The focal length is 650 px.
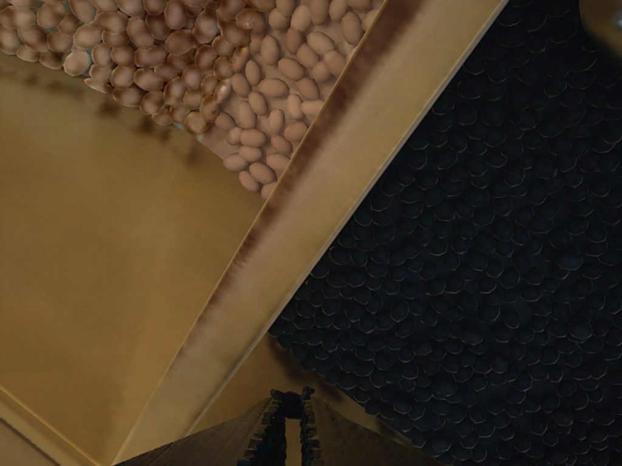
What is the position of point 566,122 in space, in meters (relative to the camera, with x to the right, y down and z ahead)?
(0.087, -0.038, 0.221)

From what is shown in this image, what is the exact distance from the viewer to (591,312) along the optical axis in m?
0.268

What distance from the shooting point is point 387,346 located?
10.89 inches

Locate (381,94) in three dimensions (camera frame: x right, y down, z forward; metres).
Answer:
(0.012, -0.023, 0.109)

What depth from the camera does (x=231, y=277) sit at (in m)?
0.146

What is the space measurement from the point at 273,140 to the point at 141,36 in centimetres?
8.1

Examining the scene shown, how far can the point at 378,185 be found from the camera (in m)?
0.251

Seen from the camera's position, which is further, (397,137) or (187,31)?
(187,31)

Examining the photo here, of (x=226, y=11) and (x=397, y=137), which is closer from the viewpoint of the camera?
(x=397, y=137)

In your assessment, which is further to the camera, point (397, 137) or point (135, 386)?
point (135, 386)

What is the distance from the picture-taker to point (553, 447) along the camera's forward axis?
0.960 feet

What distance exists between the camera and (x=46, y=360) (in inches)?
9.39

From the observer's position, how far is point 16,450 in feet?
0.756

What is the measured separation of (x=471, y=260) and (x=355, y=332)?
0.193 feet

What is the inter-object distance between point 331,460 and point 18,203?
0.224 metres

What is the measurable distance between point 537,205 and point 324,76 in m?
0.111

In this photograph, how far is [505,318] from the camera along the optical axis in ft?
0.877
